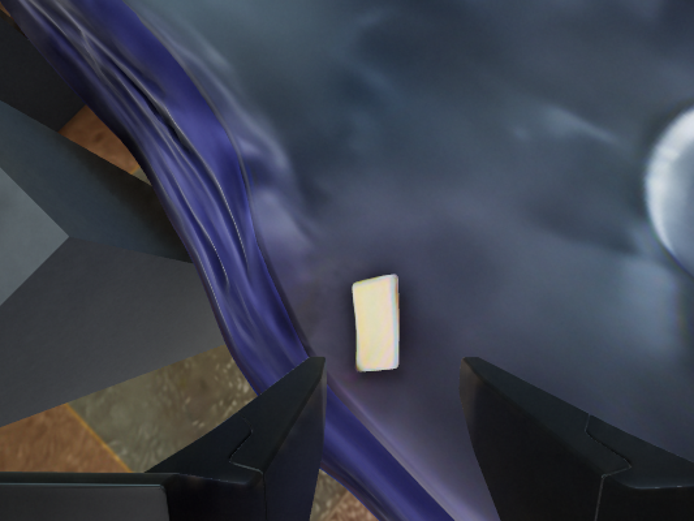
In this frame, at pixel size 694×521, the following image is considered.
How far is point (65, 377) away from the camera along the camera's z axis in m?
0.273

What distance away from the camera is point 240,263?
17.7cm

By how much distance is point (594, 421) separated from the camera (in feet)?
0.224

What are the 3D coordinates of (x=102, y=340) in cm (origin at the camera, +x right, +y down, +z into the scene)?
(-16.1, 5.2, 27.6)

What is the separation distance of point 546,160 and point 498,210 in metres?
0.026

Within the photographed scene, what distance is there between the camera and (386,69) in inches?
6.46

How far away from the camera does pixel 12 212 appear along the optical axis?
0.559 feet

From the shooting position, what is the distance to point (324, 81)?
16.4 cm

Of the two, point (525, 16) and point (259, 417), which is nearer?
point (259, 417)

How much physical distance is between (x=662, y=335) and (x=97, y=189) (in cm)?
30.0

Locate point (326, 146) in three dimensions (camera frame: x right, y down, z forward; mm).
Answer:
(-8, -43, 162)

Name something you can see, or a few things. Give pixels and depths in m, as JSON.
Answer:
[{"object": "small cream block", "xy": [382, 337], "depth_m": 0.150}]

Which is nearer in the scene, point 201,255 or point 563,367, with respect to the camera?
point 563,367

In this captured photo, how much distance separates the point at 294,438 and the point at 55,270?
0.528ft

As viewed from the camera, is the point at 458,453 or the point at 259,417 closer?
the point at 259,417

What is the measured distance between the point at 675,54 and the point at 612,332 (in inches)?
4.30

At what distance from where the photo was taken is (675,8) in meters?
0.165

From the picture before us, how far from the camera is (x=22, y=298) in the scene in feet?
0.575
